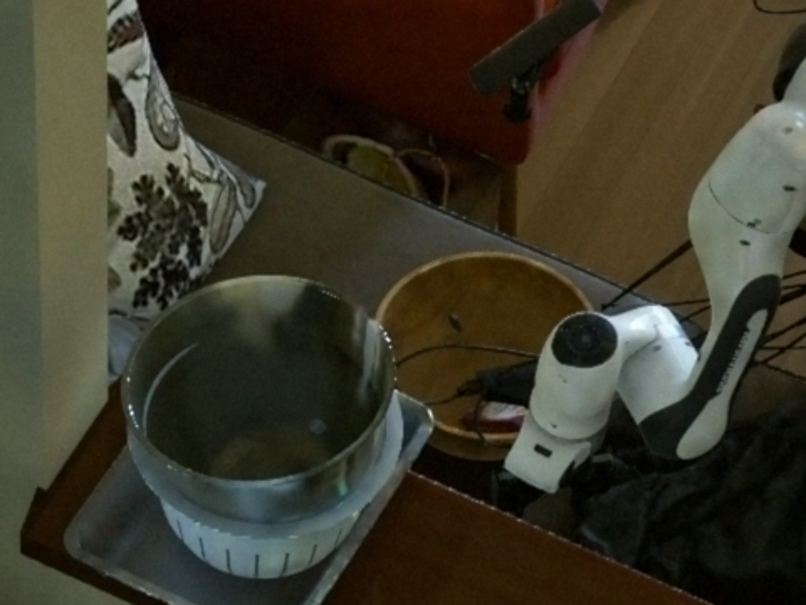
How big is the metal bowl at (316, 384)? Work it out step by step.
Real span: about 25.9 cm
Opposite edges: (124, 363), (384, 428)
Apparent span = sqrt((384 - 124)^2 + (428 - 363)^2) = 268 px
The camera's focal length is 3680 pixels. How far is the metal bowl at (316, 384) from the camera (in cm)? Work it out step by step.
Distance = focal length * real span / apparent span = 3680 * 25.9 / 268 = 355.6 cm
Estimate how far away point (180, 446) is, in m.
3.53
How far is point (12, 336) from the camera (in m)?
3.41
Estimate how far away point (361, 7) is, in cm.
472.1
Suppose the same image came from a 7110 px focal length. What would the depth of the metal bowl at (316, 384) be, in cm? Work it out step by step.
Distance = focal length * real span / apparent span = 7110 * 25.9 / 268 = 687.1 cm
